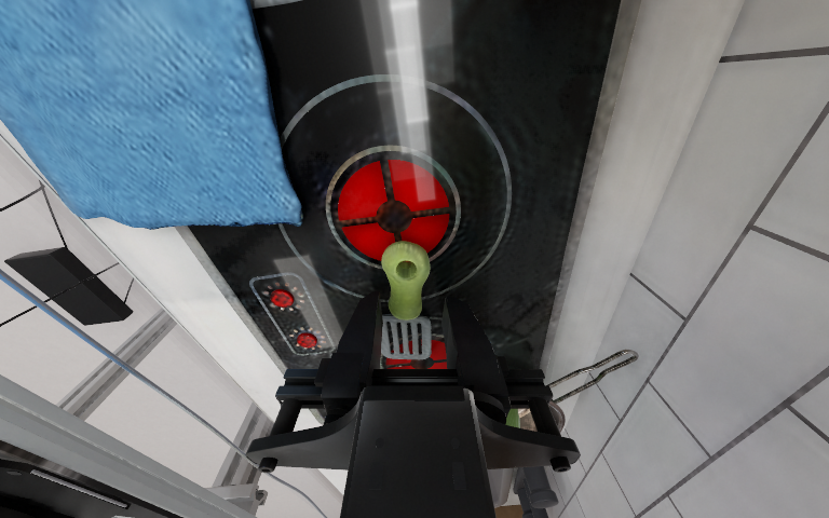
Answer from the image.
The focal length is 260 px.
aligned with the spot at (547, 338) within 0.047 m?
no

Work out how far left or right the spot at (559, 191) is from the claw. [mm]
right by 65 mm

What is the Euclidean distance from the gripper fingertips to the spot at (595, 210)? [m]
about 0.101 m

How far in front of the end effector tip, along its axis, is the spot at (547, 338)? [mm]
about 15 mm

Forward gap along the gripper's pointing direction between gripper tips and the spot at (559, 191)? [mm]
about 16 mm

